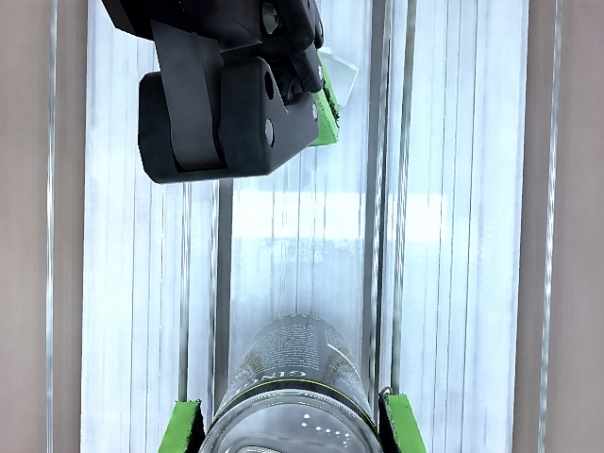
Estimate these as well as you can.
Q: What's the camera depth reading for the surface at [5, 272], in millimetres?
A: The camera is 259 millimeters from the surface at [5, 272].
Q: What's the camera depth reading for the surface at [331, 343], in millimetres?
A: The camera is 194 millimeters from the surface at [331, 343].
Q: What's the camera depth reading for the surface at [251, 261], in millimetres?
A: The camera is 248 millimeters from the surface at [251, 261].
